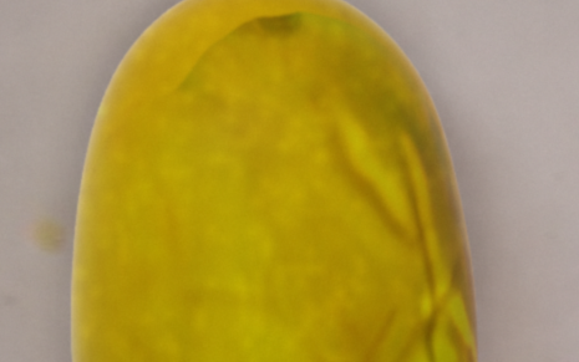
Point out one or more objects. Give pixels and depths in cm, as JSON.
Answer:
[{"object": "yellow long fruit", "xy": [238, 360], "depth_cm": 9.2}]

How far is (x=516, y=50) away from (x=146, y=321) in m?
0.069

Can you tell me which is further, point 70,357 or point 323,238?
point 70,357

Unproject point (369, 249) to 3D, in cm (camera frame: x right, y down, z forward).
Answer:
(0.7, 0.6, 9.3)

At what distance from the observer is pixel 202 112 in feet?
0.295

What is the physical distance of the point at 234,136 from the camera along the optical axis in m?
0.089

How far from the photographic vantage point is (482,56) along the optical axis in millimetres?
136

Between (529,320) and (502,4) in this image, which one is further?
(529,320)

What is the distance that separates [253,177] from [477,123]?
0.059m

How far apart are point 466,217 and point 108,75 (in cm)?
5.5

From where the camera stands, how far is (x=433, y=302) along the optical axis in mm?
99

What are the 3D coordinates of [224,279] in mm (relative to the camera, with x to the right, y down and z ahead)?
(-6, 9, 90)

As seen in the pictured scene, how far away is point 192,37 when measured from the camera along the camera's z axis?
0.093m

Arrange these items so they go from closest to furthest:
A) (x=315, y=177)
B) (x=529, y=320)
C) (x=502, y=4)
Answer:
(x=315, y=177) → (x=502, y=4) → (x=529, y=320)

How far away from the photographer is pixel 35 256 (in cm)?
13.6

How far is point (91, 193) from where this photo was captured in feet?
0.325

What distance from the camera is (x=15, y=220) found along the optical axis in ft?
0.438

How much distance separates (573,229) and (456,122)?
27mm
